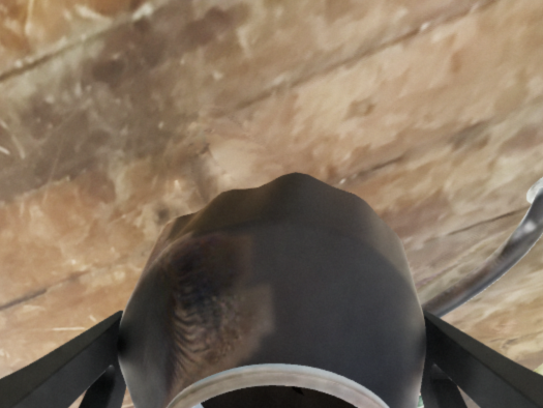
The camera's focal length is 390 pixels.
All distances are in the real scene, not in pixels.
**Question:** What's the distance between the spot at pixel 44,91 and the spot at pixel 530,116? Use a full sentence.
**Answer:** Taking depth into account, the spot at pixel 44,91 and the spot at pixel 530,116 are 17.6 centimeters apart.

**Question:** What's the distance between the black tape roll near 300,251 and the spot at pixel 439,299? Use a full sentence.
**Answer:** Taking depth into account, the black tape roll near 300,251 and the spot at pixel 439,299 are 9.9 centimeters apart.

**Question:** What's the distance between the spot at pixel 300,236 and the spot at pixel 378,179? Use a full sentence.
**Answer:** Taking depth into account, the spot at pixel 300,236 and the spot at pixel 378,179 are 7.9 centimeters apart.

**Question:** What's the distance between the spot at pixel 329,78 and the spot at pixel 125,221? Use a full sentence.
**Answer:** Taking depth into account, the spot at pixel 329,78 and the spot at pixel 125,221 are 9.8 centimeters apart.

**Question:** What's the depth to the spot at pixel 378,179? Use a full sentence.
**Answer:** By my estimate, the spot at pixel 378,179 is 15.2 centimeters from the camera.

